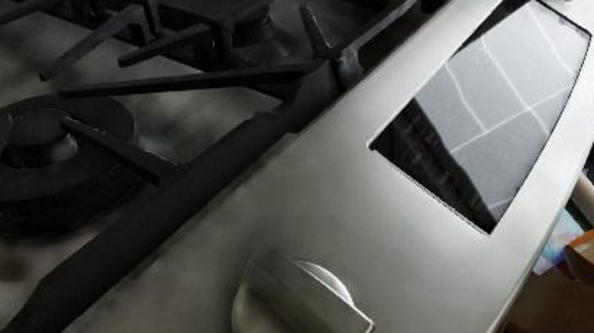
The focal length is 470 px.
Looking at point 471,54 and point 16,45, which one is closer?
point 471,54

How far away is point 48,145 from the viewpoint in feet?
0.922

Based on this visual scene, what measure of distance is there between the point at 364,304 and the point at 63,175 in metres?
0.186

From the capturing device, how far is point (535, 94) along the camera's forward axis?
35.9cm

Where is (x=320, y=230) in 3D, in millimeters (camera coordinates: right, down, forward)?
(11, 31, 225)

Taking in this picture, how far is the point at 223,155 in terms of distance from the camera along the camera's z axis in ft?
0.778

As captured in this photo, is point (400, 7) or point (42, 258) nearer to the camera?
point (42, 258)

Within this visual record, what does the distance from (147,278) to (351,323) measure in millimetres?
84

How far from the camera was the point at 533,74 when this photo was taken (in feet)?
1.233

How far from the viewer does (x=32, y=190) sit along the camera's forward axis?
0.260 meters

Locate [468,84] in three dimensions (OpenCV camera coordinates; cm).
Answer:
(12.3, -5.8, 34.2)

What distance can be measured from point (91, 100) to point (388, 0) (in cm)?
23.4

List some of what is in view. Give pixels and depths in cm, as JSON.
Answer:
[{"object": "range knob", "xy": [291, 296], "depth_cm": 16.7}]

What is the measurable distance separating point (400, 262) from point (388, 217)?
2.5cm

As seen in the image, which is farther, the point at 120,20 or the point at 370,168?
the point at 120,20

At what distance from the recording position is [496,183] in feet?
0.947

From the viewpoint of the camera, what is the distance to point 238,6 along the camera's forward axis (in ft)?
1.200

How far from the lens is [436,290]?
8.85 inches
